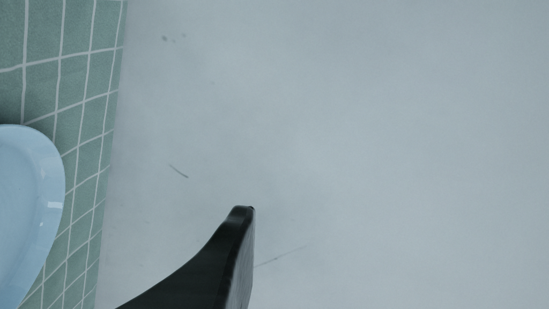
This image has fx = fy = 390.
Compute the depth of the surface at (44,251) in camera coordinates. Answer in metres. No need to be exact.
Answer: roughly 0.35 metres
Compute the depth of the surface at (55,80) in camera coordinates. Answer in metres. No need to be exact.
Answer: roughly 0.32 metres
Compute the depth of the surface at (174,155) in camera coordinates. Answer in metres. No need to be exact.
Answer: roughly 0.45 metres
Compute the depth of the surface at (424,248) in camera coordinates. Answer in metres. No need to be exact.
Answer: roughly 0.44 metres
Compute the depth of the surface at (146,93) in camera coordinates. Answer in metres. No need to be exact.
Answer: roughly 0.42 metres
